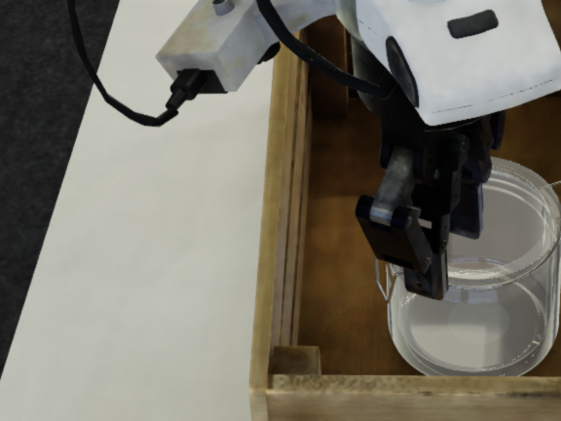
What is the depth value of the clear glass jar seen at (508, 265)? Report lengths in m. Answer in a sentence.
The clear glass jar seen at (508, 265) sits about 1.13 m away.
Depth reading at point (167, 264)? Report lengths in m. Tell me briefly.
Somewhere near 1.27 m.
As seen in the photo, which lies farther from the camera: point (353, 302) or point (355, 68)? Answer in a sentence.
The more distant is point (353, 302).
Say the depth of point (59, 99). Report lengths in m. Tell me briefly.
Somewhere near 2.47 m.
